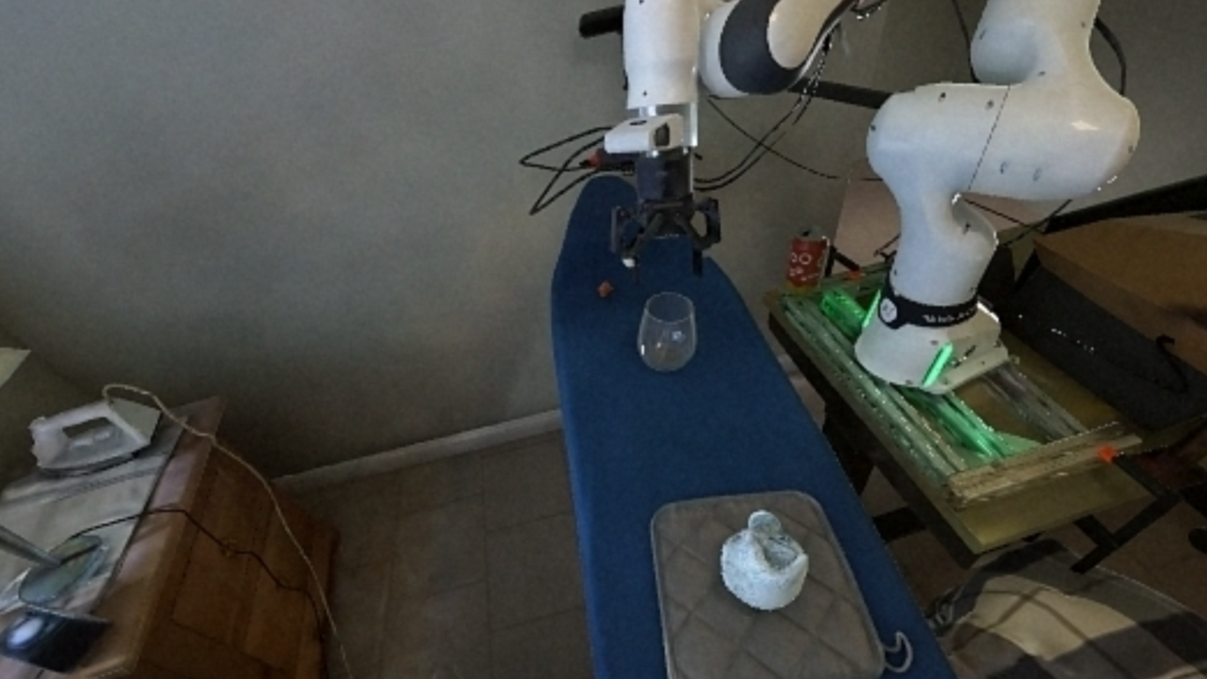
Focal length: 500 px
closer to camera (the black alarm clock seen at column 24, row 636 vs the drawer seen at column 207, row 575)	The black alarm clock
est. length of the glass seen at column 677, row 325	11.9 cm
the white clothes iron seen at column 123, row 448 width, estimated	15.0 cm
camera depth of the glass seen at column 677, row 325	70.2 cm
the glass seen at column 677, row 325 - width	8.3 cm
